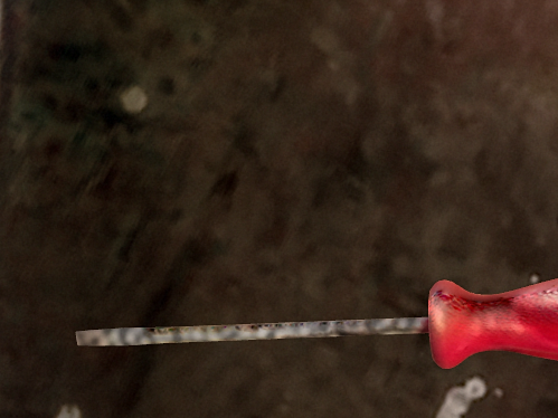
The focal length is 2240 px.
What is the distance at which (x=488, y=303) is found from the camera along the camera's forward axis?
0.592 metres

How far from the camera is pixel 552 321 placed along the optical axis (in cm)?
58.4

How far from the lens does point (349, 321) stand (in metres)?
0.603

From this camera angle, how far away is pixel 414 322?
1.965 ft

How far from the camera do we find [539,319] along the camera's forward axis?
58.6 centimetres
